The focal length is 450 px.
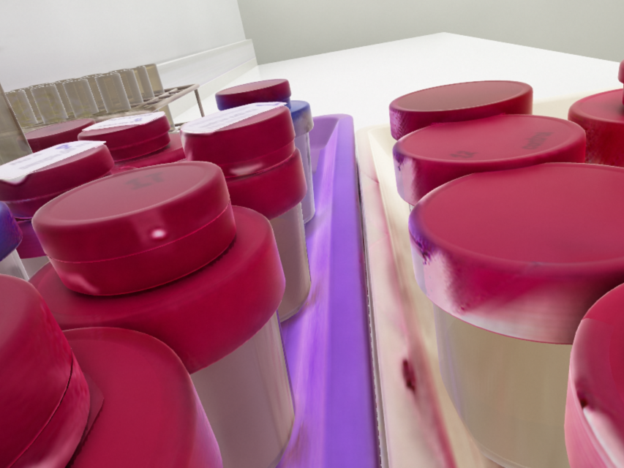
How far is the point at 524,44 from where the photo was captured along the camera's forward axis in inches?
52.39

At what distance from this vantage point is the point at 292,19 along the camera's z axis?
133.8 cm

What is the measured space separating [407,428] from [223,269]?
4.9cm

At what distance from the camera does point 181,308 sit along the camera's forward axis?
0.261 feet

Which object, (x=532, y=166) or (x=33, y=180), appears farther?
(x=33, y=180)

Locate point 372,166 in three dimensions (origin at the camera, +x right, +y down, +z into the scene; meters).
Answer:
(0.034, -0.037, 0.246)

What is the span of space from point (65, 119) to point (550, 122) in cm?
27.8

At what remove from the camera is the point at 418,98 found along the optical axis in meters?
0.188

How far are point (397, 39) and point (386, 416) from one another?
1418 millimetres

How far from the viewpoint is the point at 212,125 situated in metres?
0.142

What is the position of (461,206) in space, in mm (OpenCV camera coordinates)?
(34, -6, 99)

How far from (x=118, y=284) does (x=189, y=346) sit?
1.7cm

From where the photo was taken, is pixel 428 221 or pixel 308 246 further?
pixel 308 246

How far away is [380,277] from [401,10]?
4.483ft

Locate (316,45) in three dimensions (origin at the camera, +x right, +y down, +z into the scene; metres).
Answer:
(0.014, -0.572, 1.366)

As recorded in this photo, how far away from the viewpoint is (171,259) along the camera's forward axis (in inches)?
3.30

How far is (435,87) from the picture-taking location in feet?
0.665

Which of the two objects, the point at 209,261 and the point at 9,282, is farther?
the point at 209,261

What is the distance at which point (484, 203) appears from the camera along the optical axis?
99mm

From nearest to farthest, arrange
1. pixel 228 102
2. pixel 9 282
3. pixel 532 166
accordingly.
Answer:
pixel 9 282, pixel 532 166, pixel 228 102

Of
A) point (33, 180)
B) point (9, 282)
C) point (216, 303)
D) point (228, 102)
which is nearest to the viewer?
point (9, 282)

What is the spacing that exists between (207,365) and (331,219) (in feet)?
0.376

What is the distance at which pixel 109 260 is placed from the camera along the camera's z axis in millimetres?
81
